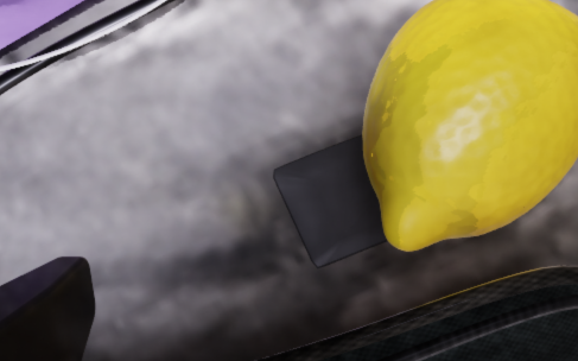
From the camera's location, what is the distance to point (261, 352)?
214 millimetres

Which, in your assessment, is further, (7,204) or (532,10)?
(7,204)

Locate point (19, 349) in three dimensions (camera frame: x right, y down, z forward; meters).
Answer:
(-0.034, 0.021, 0.095)

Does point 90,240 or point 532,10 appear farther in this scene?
point 90,240

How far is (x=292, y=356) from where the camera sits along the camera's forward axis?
16.6 centimetres

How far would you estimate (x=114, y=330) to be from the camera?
0.22 metres

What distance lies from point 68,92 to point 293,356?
0.388ft

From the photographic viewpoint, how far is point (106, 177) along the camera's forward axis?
0.755 ft

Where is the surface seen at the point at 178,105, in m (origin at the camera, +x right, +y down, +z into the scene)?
(-0.034, -0.023, 0.232)

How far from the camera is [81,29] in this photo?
0.24m

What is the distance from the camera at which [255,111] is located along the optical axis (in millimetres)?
231

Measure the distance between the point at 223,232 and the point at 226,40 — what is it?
0.06 metres

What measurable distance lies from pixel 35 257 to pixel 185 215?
0.05 meters

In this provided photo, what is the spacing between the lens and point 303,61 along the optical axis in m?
0.23

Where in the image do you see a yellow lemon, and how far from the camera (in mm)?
(450, 115), 175 mm

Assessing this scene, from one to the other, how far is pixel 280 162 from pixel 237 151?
0.044 ft

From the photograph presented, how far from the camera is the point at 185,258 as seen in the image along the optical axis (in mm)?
224
